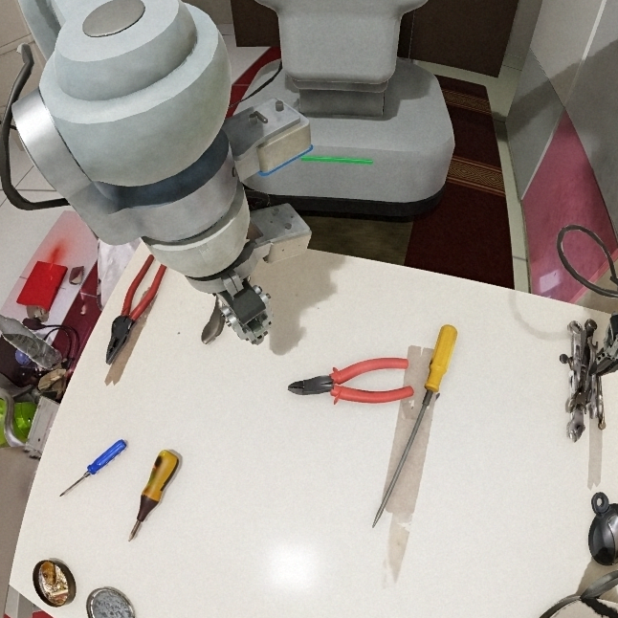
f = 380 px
<question>Where along the depth axis is the red handled combination pliers @ <120, 340>, counting from the camera? Measure in centimetres. Roughly is fine. Answer in JSON.</question>
<answer>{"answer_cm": 50}</answer>
<question>Where along the depth axis is the yellow screwdriver @ <446, 338>, counting from the camera? Measure in centimetres. Roughly is fine. Answer in JSON.</question>
<answer>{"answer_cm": 47}</answer>
<question>Where along the depth axis is the point at <128, 200>, counting from the camera? Measure in centimetres. Roughly is fine. Answer in JSON.</question>
<answer>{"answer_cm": 18}</answer>
<question>Where along the depth axis is the red handled side cutters @ <340, 377>, counting from the camera? Measure in centimetres. Roughly is fine. Answer in JSON.</question>
<answer>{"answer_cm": 46}</answer>
<question>Where along the depth axis is the point at <421, 171>, counting from the camera? Measure in centimetres. Roughly is fine. Answer in JSON.</question>
<answer>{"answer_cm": 80}</answer>
